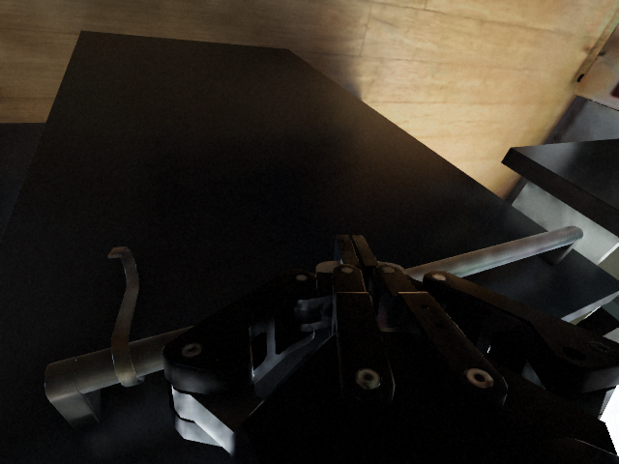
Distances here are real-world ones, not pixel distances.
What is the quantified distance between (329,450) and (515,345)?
81mm

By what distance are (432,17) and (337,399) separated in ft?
3.923

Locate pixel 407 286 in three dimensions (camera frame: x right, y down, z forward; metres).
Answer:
(0.035, 0.020, 0.113)

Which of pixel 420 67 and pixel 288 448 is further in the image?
pixel 420 67

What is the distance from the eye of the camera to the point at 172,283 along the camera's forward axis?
18.4cm

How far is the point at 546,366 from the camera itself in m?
0.086

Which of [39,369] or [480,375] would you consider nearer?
[480,375]

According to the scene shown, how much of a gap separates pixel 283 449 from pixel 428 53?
4.062ft

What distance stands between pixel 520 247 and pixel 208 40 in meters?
0.833

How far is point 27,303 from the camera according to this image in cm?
16.1

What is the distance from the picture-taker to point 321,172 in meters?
0.315

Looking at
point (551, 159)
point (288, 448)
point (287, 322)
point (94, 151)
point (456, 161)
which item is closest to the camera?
point (288, 448)

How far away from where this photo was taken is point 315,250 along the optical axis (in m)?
0.225

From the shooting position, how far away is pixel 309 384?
0.076 m

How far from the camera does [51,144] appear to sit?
27.6 centimetres

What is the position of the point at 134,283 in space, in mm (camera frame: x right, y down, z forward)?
(-86, 26, 156)

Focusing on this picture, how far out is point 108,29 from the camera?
0.683 m
